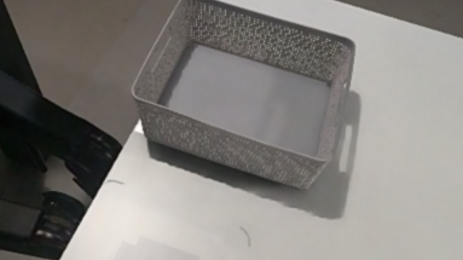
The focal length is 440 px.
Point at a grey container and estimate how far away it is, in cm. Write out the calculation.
Pixel: (223, 97)
Edges: (221, 163), (265, 13)
Apparent size = sqrt((265 - 221)^2 + (163 - 13)^2) = 156 px
Physical size: about 29.9 cm
Depth = focal length * physical size / apparent size = 440 * 29.9 / 156 = 84.3 cm
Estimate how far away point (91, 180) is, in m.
1.051
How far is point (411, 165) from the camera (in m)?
0.816
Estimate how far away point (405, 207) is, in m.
0.766
